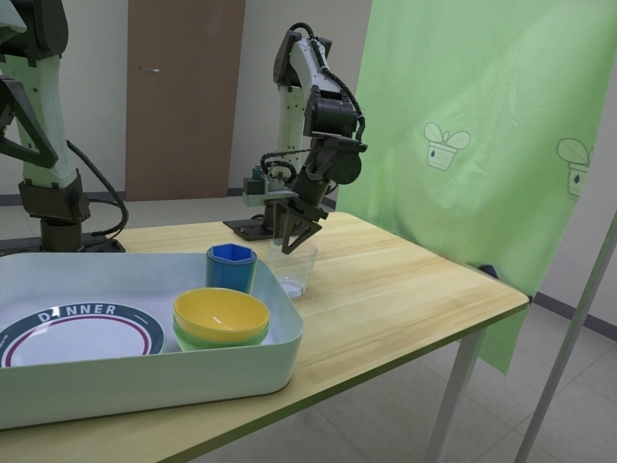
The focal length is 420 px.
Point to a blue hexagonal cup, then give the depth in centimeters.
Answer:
(239, 255), 65.5 centimeters

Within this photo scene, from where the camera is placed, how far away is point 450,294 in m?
0.870

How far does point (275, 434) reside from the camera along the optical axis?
1403mm

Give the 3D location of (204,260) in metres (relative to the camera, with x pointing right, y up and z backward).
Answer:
(-0.167, -0.046, -0.683)

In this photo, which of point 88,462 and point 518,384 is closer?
point 88,462

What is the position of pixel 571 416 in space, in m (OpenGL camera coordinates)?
(1.070, -0.753, -1.725)

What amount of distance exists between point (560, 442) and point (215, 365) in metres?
1.650

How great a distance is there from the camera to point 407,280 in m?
0.902

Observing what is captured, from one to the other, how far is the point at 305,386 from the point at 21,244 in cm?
59.6

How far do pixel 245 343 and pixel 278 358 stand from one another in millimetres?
42

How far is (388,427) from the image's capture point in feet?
4.959

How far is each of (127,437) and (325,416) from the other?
120.7 centimetres

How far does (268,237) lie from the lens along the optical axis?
0.999 m

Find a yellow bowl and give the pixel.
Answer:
(243, 313)

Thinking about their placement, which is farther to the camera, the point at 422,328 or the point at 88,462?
the point at 422,328

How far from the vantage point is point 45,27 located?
1.767 ft

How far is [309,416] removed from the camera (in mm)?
1469

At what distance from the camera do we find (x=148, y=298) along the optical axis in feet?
2.177

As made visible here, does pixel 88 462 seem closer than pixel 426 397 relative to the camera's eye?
Yes
